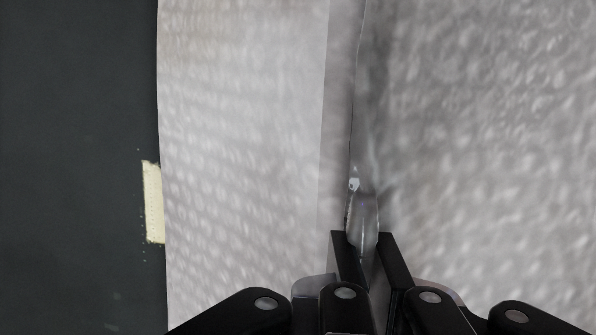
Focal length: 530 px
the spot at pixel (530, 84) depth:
7.0 inches
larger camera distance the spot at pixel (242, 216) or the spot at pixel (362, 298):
the spot at pixel (242, 216)
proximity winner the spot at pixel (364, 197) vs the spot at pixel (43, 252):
the spot at pixel (364, 197)
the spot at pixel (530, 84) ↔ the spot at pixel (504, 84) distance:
0.4 inches
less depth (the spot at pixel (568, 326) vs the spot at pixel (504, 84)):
the spot at pixel (568, 326)
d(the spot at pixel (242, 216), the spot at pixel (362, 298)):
4.5 inches
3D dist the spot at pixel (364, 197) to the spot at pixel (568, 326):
2.5 inches
